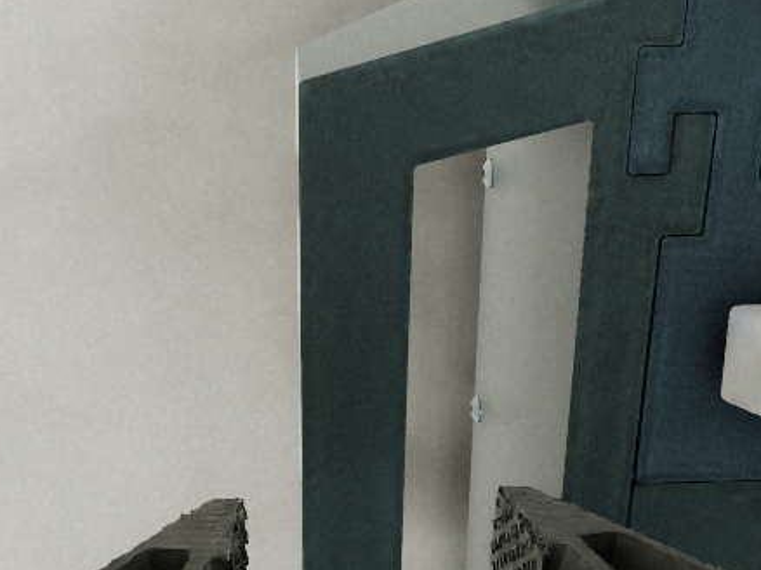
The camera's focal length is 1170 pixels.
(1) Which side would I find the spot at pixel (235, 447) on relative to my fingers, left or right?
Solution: Left.
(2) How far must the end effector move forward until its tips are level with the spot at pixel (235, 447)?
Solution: 0.102 m.
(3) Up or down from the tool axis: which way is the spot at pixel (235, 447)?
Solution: Down.
